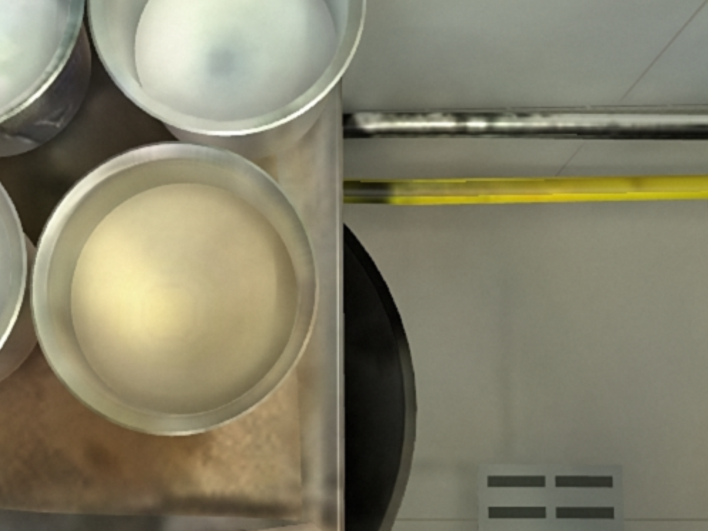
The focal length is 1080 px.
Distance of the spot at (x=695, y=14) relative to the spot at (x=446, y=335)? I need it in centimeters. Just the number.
59.5
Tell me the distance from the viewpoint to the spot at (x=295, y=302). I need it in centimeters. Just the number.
49.9
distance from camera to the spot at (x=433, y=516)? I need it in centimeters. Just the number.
132.5
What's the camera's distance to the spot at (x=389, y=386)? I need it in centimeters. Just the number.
104.8
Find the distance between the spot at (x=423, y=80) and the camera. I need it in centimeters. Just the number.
98.5
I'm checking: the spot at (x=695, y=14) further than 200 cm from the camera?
No
